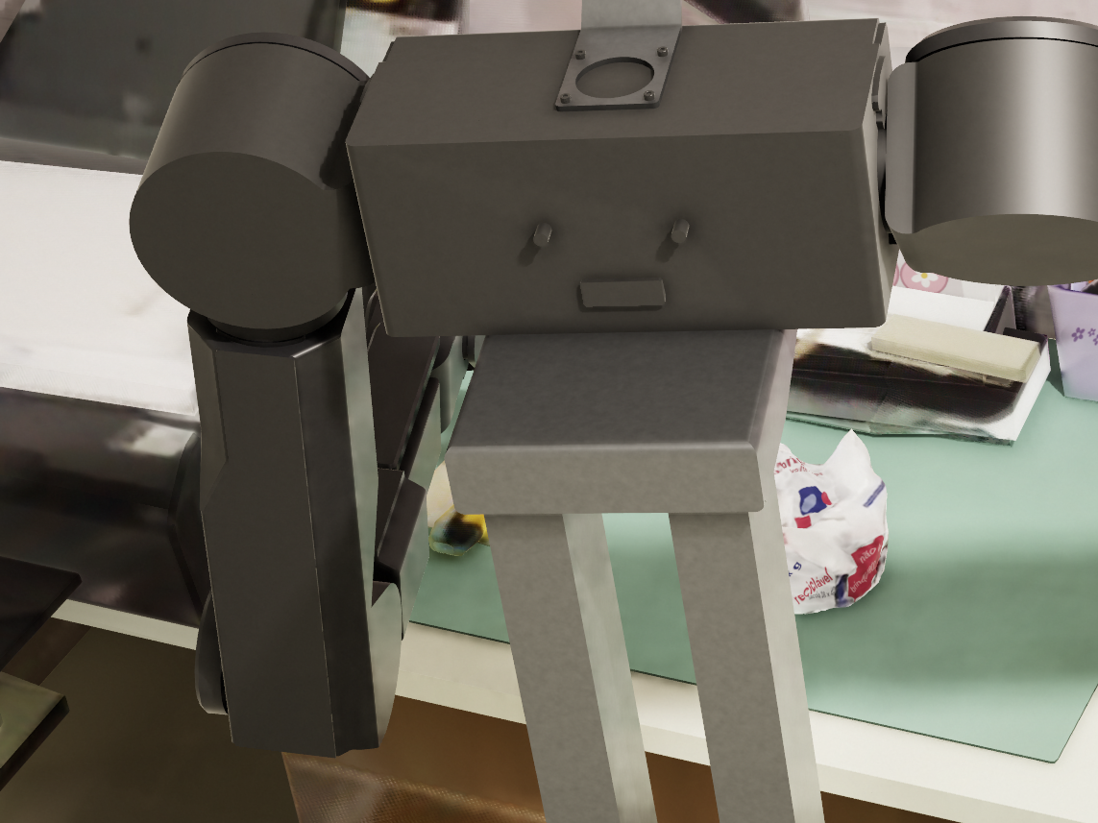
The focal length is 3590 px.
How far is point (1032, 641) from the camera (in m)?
2.407
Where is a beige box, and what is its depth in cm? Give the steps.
Location: (910, 330)
Edge pixels: (876, 331), (1037, 363)
Span in the image = √((1037 - 876)² + (363 - 331)²) = 164 px
True span ≈ 12.4 cm
Depth = focal length · true span / span in the image = 3590 · 12.4 / 164 = 271.4 cm
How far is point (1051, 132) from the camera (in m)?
1.738
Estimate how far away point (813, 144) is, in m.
1.739
